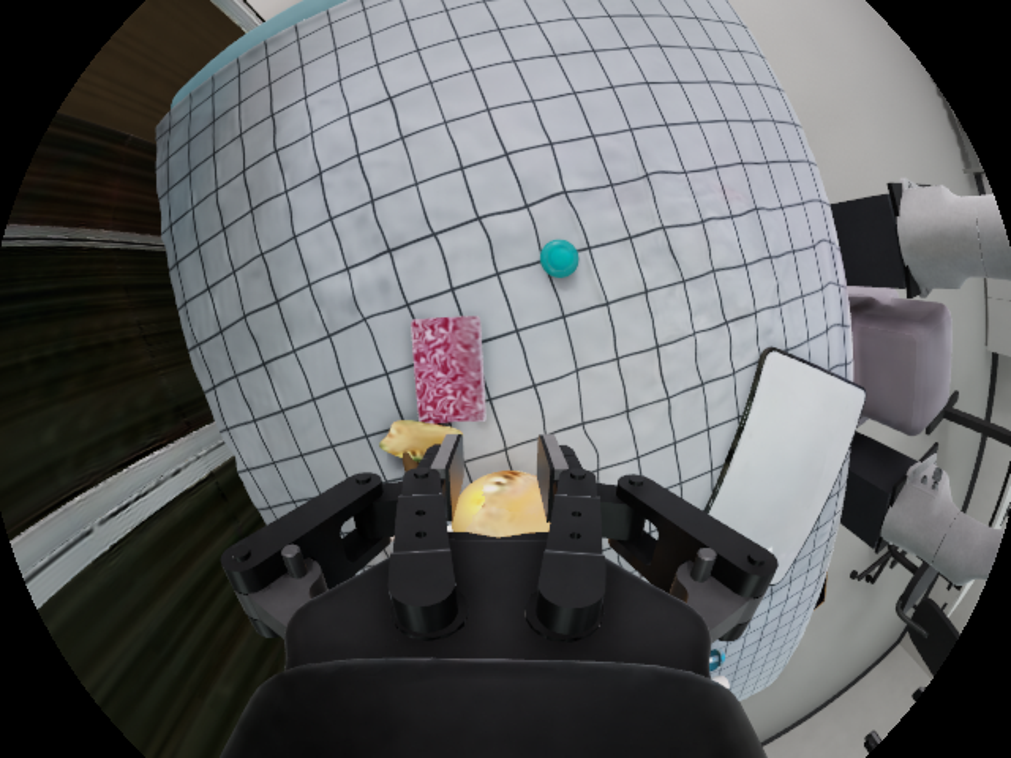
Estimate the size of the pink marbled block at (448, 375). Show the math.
Actual size ≈ 8.6 cm
Opposite edges: (445, 317), (451, 421)
Size in pixels = √((451 − 445)² + (421 − 317)²) = 104 px
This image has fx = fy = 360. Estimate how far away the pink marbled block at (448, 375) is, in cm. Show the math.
Distance = focal length × actual size ÷ size in pixels = 360 × 8.6 ÷ 104 = 29.8 cm
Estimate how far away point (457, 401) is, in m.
0.294
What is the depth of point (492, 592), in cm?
6.3
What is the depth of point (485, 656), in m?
0.047
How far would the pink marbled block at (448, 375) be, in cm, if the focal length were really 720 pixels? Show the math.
Distance = focal length × actual size ÷ size in pixels = 720 × 8.6 ÷ 104 = 59.5 cm
